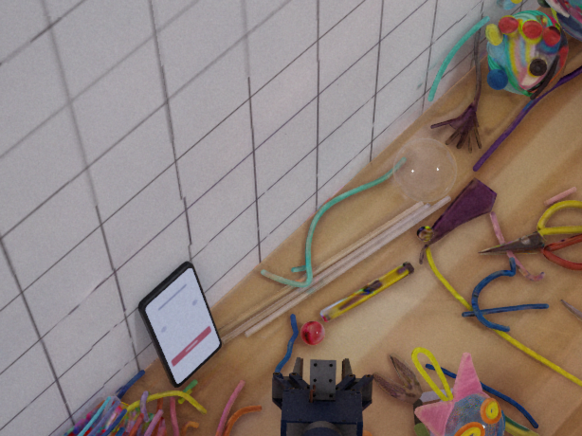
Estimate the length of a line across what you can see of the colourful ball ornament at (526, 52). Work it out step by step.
Actual size ≈ 11.1 cm
Opposite edges: (524, 10), (529, 98)
Apparent size = √((529 − 524)² + (98 − 10)²) = 88 px
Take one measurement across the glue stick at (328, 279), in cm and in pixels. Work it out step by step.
Actual size ≈ 31.5 cm
Opposite edges: (245, 335), (450, 197)
Apparent size = √((450 − 245)² + (335 − 197)²) = 247 px
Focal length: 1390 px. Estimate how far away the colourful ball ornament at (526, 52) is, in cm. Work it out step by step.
Depth = focal length × actual size / apparent size = 1390 × 11.1 / 88 = 175.3 cm
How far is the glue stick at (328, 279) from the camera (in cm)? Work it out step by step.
Depth = focal length × actual size / apparent size = 1390 × 31.5 / 247 = 177.3 cm
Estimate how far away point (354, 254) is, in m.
1.70
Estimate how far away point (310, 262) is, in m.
1.69
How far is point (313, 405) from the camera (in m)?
1.41
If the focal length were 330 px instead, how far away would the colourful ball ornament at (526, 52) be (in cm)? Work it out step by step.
Depth = focal length × actual size / apparent size = 330 × 11.1 / 88 = 41.6 cm
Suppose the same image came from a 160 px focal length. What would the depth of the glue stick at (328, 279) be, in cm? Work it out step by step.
Depth = focal length × actual size / apparent size = 160 × 31.5 / 247 = 20.4 cm
